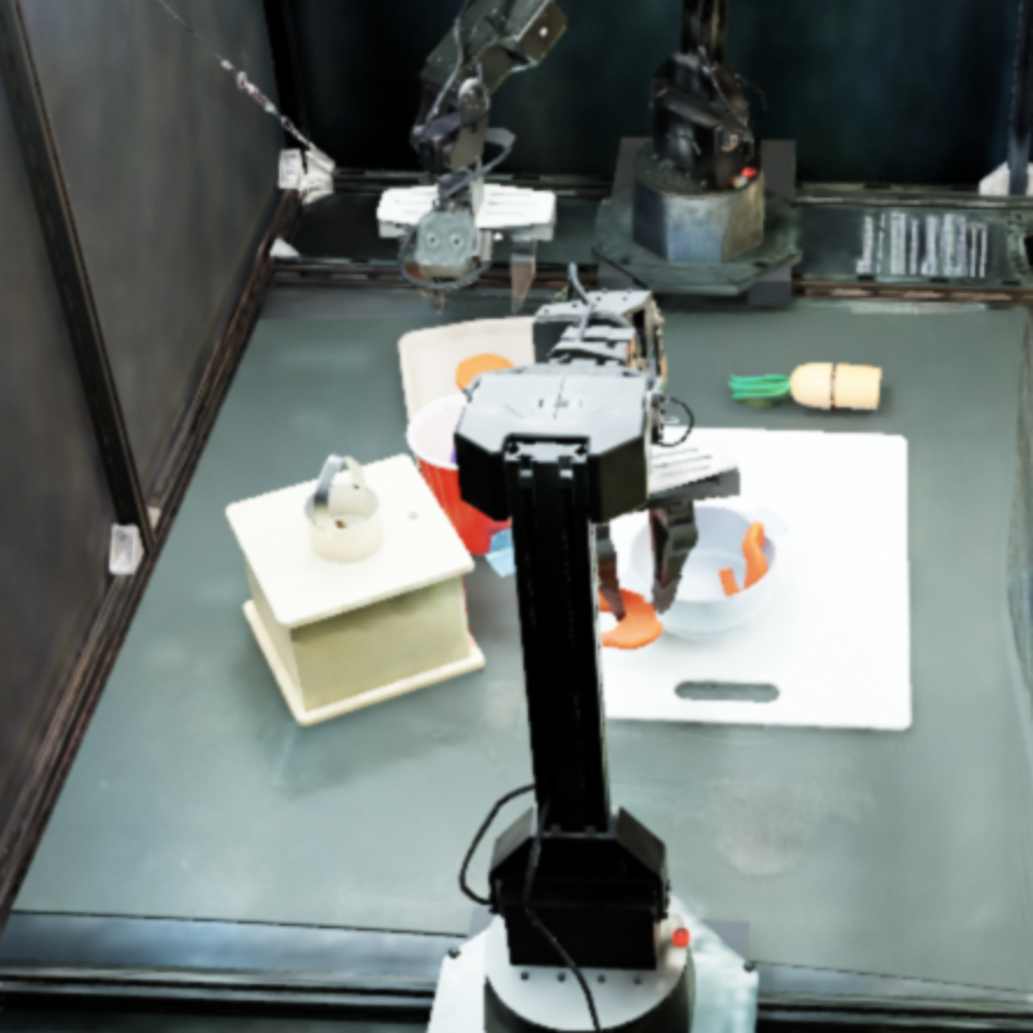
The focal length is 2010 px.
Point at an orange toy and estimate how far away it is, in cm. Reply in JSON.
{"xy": [810, 380], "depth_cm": 180.0}
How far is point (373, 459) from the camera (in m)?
1.771
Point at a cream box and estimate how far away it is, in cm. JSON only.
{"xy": [371, 659], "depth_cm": 151.9}
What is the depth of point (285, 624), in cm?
145.0
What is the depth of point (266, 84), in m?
2.026
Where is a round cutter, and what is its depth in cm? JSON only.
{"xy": [352, 543], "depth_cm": 148.6}
